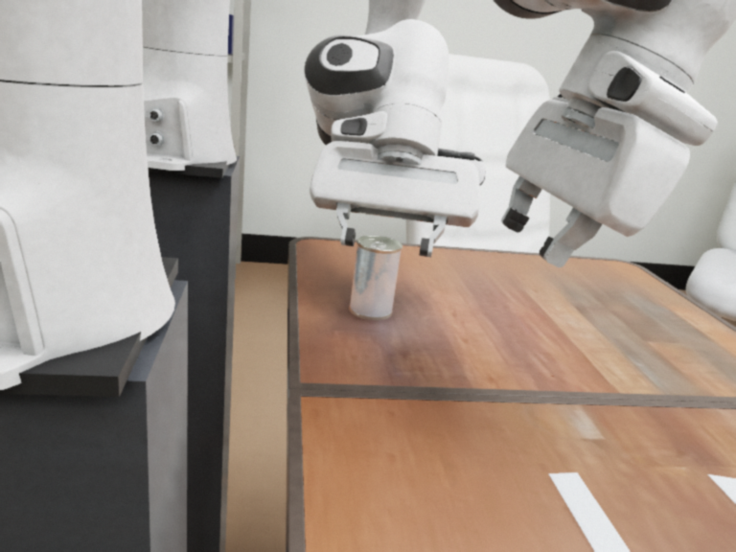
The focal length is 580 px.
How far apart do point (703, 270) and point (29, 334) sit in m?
2.178

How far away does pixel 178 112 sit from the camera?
2.408 ft

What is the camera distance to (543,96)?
5.876 feet

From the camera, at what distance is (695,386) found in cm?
62.9

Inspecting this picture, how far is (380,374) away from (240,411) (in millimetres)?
1234

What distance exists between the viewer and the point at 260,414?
1.706 metres

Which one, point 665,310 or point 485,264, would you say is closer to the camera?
point 665,310

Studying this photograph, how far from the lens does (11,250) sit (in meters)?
0.273

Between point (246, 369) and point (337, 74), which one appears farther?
point (246, 369)

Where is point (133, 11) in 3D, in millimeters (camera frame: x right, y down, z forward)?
(-121, -136, 299)

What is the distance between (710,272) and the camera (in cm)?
198.3

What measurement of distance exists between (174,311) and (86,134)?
0.140 metres

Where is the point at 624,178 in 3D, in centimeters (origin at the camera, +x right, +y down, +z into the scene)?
(17.2, -6.5, 38.9)

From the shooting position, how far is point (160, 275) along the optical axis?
36.2 centimetres

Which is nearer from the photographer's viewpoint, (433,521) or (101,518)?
(101,518)

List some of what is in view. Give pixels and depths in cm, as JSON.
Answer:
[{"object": "silver can", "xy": [371, 276], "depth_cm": 66.6}]

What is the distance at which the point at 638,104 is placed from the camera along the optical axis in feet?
1.269

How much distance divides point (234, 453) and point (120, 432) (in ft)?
4.234
